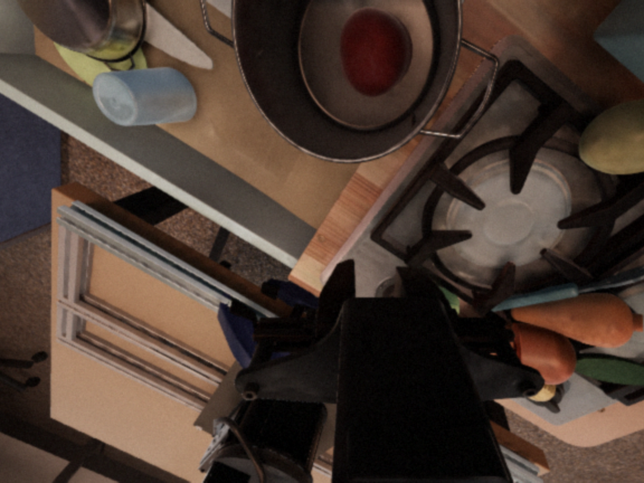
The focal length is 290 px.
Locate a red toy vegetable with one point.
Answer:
(372, 63)

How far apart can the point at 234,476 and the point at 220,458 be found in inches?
0.77

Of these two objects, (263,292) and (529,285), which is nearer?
(529,285)

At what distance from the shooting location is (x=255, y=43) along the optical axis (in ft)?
0.453

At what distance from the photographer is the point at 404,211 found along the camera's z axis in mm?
198

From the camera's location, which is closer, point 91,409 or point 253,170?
point 253,170

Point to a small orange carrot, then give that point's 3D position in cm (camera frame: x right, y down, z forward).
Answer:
(575, 315), at (15.9, 4.6, 15.8)

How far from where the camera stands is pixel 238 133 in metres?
0.306

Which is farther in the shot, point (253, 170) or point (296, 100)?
point (253, 170)

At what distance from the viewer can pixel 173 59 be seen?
0.289 metres

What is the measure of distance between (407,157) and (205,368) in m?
0.352

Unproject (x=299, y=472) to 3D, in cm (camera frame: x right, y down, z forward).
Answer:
(-1.6, 20.2, 25.6)

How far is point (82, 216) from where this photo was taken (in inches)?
11.97

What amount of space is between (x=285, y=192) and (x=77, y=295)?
27.3 cm

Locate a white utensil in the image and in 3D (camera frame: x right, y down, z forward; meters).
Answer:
[154, 31], at (-0.143, -0.186, 0.276)

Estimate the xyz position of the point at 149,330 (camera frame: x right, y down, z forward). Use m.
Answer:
(-0.208, 0.110, 0.389)

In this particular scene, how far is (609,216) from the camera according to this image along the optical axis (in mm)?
142

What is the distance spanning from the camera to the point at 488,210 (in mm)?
173

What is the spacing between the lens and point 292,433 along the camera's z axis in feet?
0.908

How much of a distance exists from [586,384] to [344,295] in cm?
27.7
